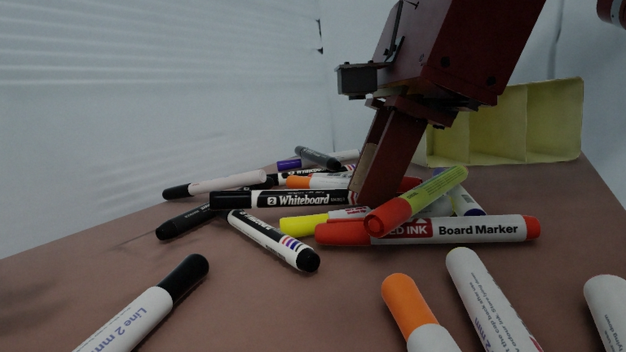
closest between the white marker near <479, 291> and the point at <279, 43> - the white marker near <479, 291>
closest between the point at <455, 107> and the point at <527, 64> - the point at <455, 107>
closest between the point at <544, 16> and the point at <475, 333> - the point at <475, 333>
